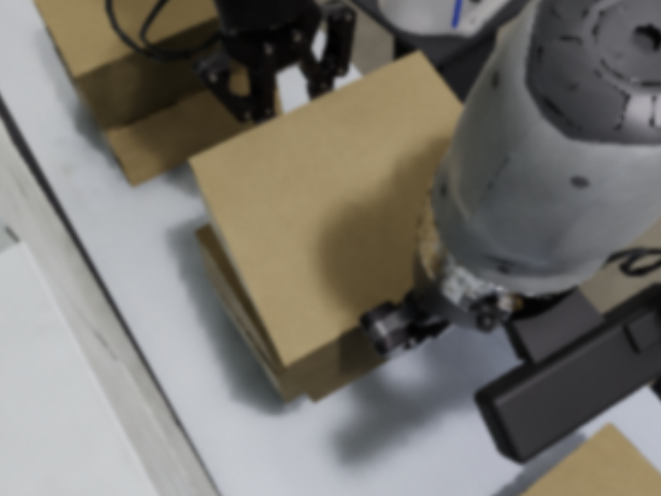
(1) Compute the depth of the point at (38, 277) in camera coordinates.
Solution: 16 in
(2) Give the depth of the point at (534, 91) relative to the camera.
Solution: 9 in
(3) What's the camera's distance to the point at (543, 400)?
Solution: 14 in
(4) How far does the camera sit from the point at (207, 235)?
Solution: 29 in
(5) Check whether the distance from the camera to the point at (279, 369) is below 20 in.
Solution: no
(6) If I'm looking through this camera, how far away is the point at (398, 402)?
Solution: 32 in
